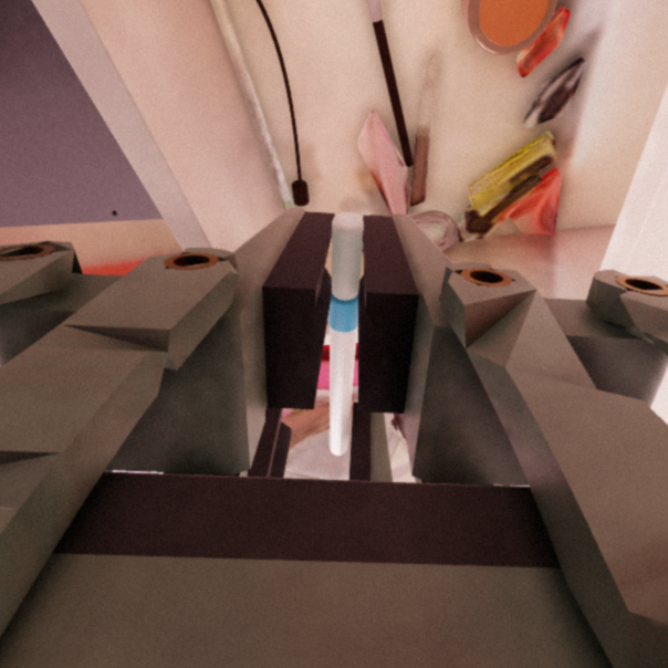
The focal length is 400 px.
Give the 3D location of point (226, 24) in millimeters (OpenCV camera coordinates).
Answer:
(-59, -173, 205)

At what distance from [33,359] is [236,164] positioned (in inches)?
8.76

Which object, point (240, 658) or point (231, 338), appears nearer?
point (240, 658)

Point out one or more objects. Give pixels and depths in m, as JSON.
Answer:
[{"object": "white marker", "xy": [348, 309], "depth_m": 0.105}, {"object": "yellow block", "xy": [497, 180], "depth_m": 0.256}]

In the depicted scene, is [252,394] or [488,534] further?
[252,394]

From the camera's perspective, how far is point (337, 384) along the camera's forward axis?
0.136m

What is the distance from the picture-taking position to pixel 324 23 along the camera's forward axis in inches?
8.04

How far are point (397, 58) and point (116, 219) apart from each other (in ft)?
1.779

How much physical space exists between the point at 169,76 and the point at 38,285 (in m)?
0.163

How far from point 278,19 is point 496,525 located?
10.43 inches

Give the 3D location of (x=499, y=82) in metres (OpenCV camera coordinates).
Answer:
(0.102, -0.155, 0.218)

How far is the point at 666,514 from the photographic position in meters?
0.019

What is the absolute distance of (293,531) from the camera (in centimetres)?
2.4

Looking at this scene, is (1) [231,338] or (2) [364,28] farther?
(2) [364,28]

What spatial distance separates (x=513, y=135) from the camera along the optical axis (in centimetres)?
24.2

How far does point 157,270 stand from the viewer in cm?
4.5

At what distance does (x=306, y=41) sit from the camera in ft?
0.696

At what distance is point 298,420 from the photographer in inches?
32.00
